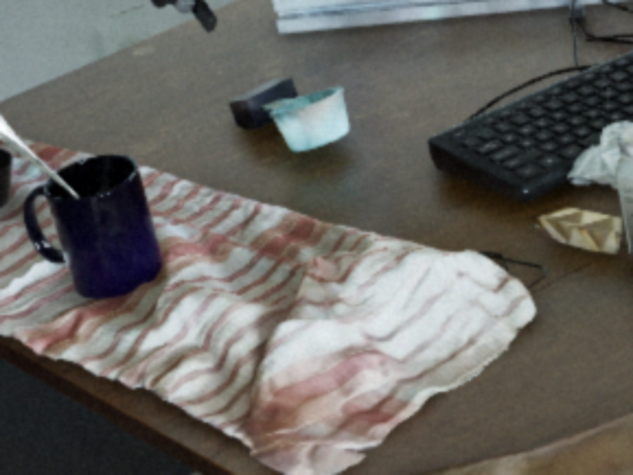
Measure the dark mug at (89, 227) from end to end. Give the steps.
Real size ~ 12.4 cm
Opposite edges: (72, 162), (109, 297)
Size in pixels = sqrt((109 - 72)**2 + (297 - 162)**2) = 140 px
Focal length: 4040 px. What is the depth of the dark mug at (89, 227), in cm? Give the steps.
Distance = focal length * real size / size in pixels = 4040 * 12.4 / 140 = 357.8 cm
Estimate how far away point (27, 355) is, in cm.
338.7
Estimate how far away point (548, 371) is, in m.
3.204
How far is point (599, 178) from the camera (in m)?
3.492
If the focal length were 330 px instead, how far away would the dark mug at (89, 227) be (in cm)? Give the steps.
Distance = focal length * real size / size in pixels = 330 * 12.4 / 140 = 29.2 cm
